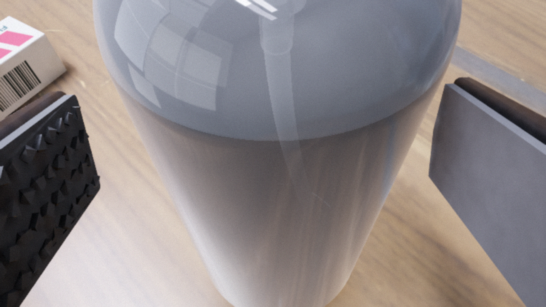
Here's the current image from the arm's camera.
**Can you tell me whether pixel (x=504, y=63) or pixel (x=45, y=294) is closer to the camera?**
Pixel (x=45, y=294)

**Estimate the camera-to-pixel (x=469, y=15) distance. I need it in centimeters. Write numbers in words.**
Twenty-eight centimetres

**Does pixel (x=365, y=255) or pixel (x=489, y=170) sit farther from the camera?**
Pixel (x=365, y=255)

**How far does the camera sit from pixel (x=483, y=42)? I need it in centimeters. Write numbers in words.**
Twenty-six centimetres

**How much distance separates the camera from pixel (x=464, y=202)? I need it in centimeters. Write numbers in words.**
Eight centimetres

